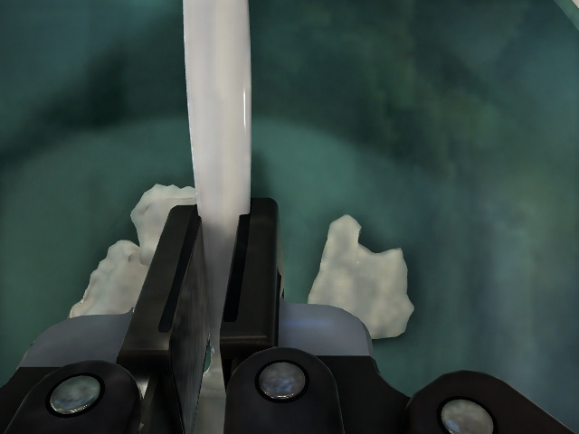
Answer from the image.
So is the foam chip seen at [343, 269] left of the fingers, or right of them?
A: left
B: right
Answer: B
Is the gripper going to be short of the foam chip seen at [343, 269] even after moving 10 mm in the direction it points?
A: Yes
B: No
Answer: A
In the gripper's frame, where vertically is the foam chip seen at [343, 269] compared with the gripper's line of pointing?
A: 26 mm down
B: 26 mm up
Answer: A
